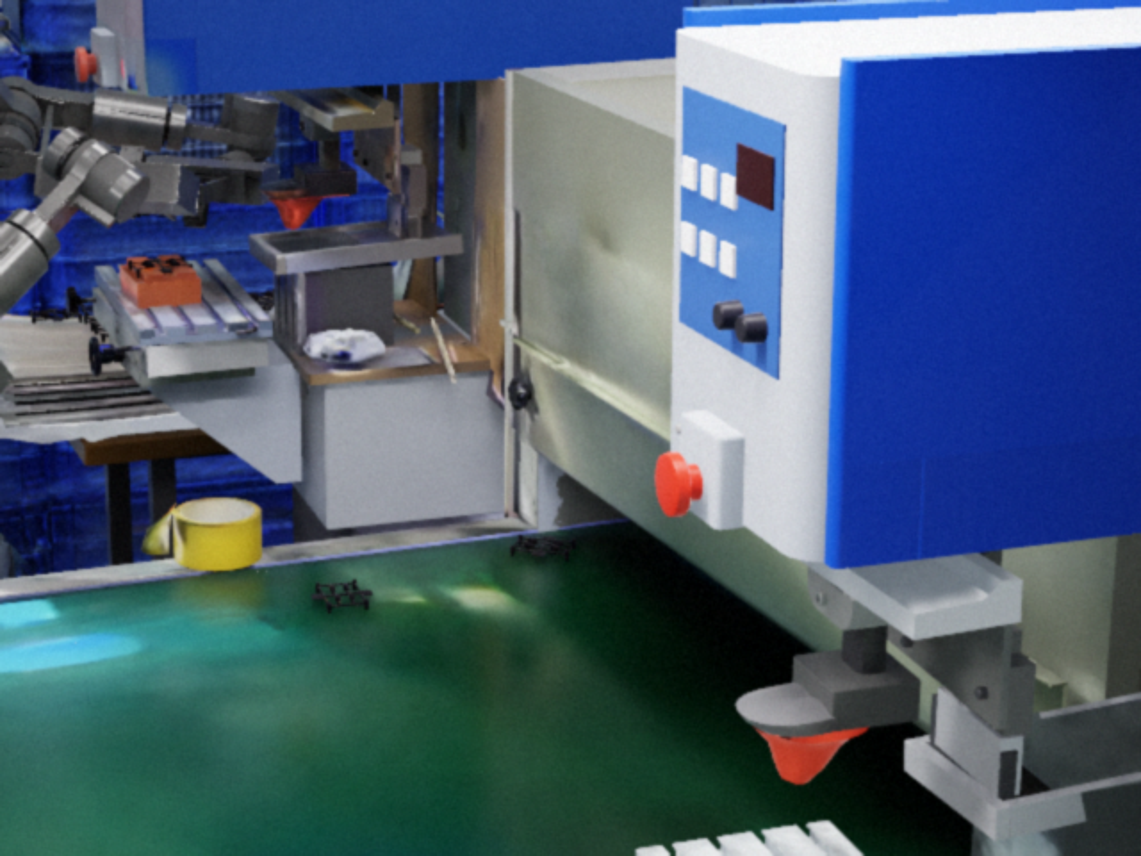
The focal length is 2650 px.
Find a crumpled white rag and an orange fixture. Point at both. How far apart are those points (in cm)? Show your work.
Crumpled white rag: at (334, 350), depth ~ 297.2 cm
Orange fixture: at (154, 286), depth ~ 294.6 cm
Gap in the image plane ~ 21.0 cm
Depth gap = 297.2 - 294.6 = 2.6 cm
Distance = sqrt(gap in the image plane**2 + depth gap**2) = sqrt(21.0**2 + 2.6**2) = 21.2 cm
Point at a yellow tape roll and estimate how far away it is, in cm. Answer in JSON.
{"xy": [223, 537], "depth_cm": 276.8}
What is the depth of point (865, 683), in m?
1.61
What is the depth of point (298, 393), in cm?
303.2
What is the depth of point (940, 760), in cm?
172.2
